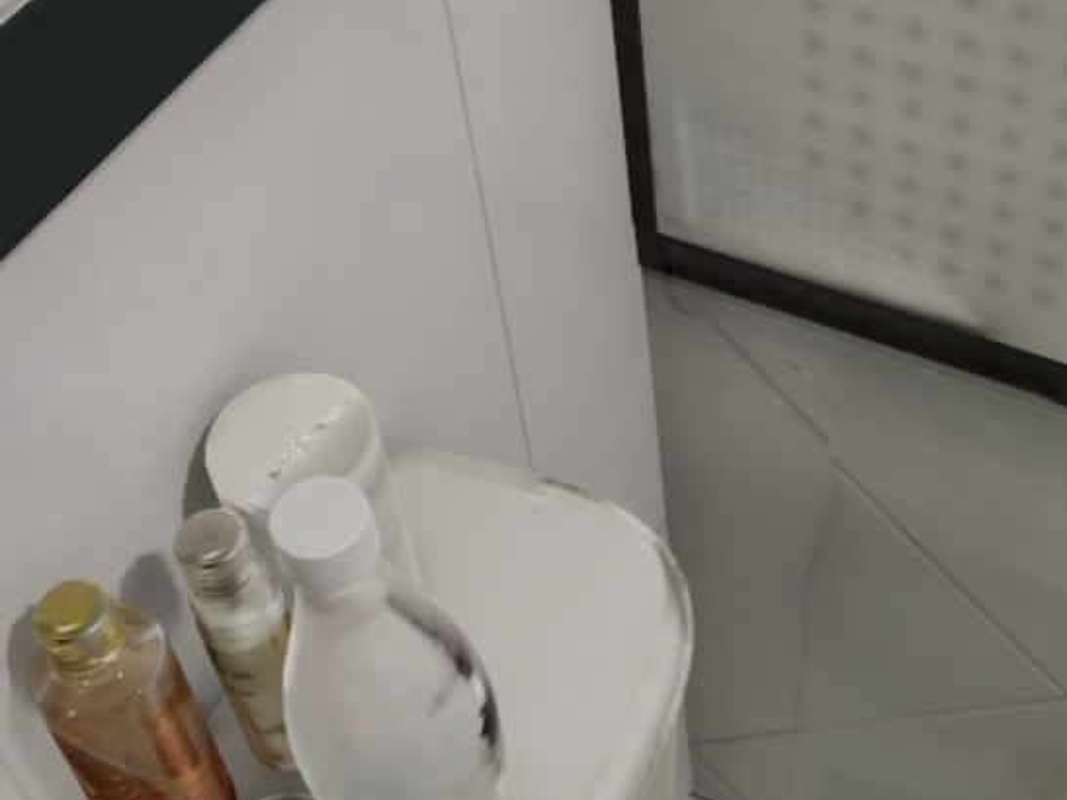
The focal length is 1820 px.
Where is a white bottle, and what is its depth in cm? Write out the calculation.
Location: (417, 685)
Edge pixels: (283, 703), (481, 661)
Size in the image = √((481 − 283)² + (703 − 661)²) = 202 px
Actual size ≈ 6.3 cm
Depth = focal length × actual size ÷ size in the image = 1820 × 6.3 ÷ 202 = 56.8 cm
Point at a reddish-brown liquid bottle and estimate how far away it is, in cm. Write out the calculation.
Location: (131, 724)
Edge pixels: (74, 774), (199, 710)
Size in the image = √((199 − 74)² + (774 − 710)²) = 140 px
Actual size ≈ 4.6 cm
Depth = focal length × actual size ÷ size in the image = 1820 × 4.6 ÷ 140 = 59.8 cm
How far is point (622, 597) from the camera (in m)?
0.749
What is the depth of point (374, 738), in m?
0.553
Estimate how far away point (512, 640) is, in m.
0.739
